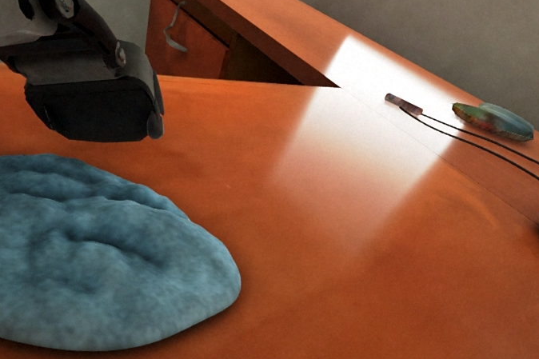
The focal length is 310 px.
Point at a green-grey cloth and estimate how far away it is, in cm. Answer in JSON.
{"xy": [513, 126], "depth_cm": 53.0}
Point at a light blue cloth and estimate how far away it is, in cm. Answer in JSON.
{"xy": [99, 253], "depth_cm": 11.0}
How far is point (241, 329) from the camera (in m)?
0.134
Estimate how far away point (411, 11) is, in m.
0.920
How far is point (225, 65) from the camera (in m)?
0.723
